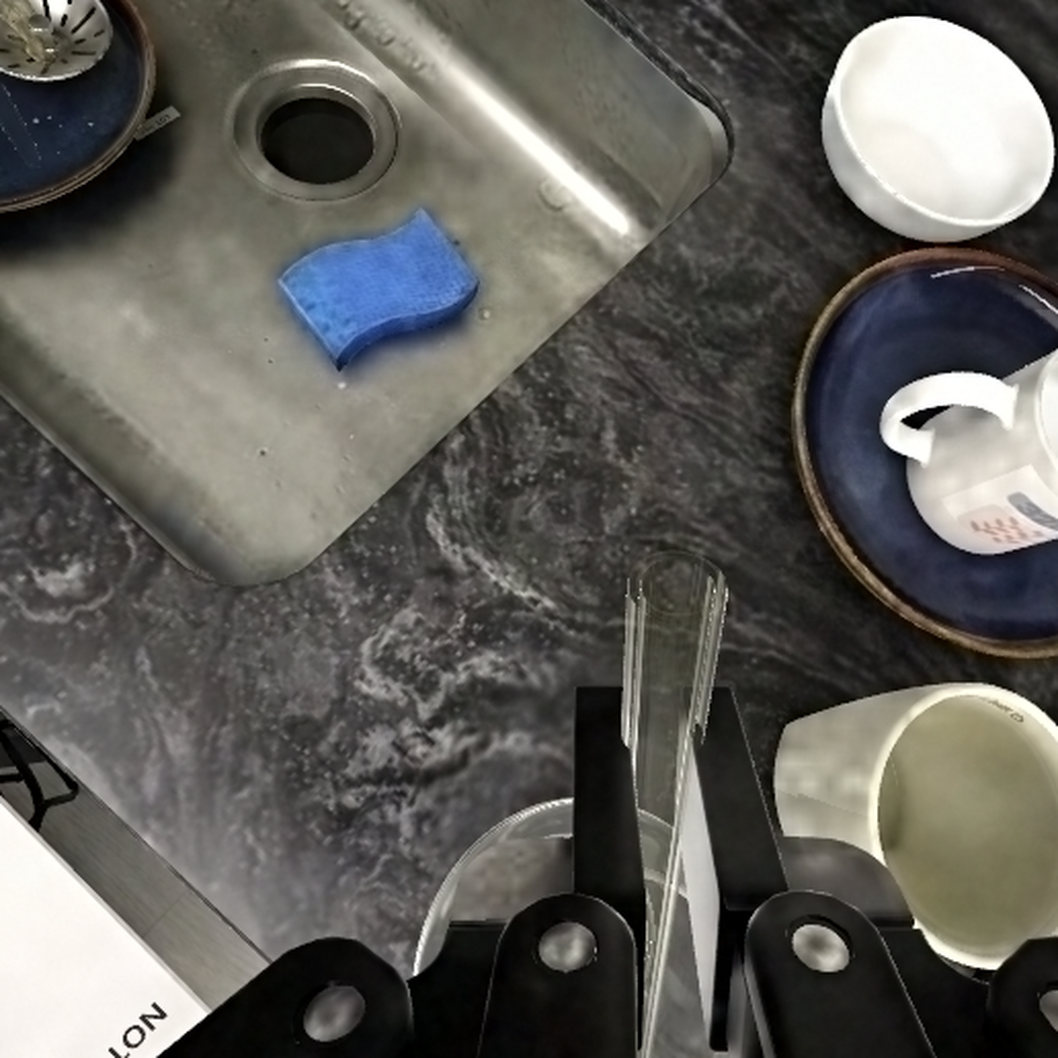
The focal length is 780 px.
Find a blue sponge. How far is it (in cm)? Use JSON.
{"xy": [415, 292], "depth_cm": 53.3}
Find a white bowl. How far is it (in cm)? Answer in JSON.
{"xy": [931, 119], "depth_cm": 49.2}
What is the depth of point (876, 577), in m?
0.390
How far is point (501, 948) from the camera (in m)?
0.066
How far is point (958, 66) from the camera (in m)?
0.477
